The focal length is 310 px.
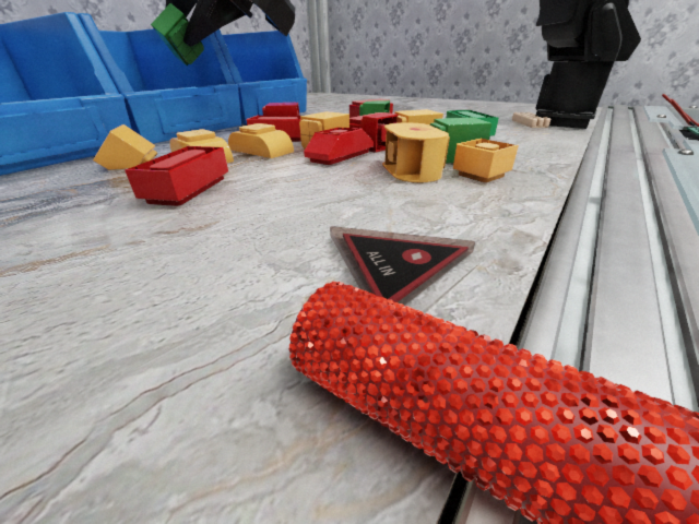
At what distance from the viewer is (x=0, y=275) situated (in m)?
0.142

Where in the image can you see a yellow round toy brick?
(407, 143)

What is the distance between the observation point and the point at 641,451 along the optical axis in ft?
0.151

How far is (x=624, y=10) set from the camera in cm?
33.0

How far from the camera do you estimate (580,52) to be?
0.415 metres

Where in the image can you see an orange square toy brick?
(468, 161)

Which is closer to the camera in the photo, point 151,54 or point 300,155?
point 300,155

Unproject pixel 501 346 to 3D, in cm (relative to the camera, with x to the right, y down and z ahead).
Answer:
(3.2, 1.8, 6.5)

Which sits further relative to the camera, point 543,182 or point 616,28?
point 616,28

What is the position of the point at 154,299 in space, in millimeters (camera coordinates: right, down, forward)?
(-78, 15, 126)

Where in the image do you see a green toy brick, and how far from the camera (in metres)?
(168,20), 0.333 metres

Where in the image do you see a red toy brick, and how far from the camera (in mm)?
(160, 176), 193 mm

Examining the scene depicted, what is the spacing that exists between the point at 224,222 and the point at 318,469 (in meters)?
0.150

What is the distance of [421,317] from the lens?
7.4 centimetres

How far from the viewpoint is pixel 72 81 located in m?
0.339

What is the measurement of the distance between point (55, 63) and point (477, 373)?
505 millimetres

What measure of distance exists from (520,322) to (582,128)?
1.073 ft

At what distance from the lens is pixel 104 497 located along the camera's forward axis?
69 millimetres

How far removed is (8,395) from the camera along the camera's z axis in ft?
0.296

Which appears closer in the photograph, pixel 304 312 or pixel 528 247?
pixel 304 312

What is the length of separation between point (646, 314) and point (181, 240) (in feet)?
0.686

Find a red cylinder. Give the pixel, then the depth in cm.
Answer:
(485, 427), 5.5 cm
